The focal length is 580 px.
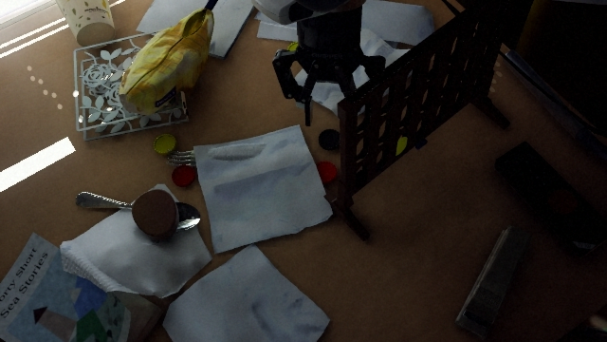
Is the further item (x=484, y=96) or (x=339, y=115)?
(x=484, y=96)

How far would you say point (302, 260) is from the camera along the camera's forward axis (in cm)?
75.2

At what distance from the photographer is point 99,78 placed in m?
0.873

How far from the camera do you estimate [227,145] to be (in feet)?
2.747

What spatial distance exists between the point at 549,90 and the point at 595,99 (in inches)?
40.32

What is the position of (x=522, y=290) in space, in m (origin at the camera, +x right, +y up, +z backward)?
(0.266, -0.145, -0.713)

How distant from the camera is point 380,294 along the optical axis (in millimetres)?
724

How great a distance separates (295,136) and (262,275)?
20.7cm

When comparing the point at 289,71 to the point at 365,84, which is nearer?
the point at 365,84

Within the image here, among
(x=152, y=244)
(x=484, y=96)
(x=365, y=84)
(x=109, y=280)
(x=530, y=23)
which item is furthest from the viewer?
(x=530, y=23)

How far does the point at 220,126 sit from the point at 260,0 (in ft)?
0.893

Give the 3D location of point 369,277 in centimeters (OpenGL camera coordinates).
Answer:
(8.3, -13.4, -73.5)

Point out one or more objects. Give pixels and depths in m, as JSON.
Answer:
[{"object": "spoon", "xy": [91, 202], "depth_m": 0.812}, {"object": "grey stapler", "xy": [508, 244], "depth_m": 0.700}, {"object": "white paper", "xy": [271, 168], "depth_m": 0.801}, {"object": "brown game rack", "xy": [417, 59], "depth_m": 0.588}, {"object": "yellow pouch", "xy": [170, 76], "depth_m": 0.798}, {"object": "black disc", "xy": [331, 135], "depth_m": 0.835}]

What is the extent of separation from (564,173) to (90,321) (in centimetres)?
63.5

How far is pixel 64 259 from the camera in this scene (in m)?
0.727

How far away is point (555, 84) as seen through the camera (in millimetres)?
1745

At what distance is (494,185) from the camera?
0.783 meters

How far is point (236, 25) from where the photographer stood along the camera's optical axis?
37.03 inches
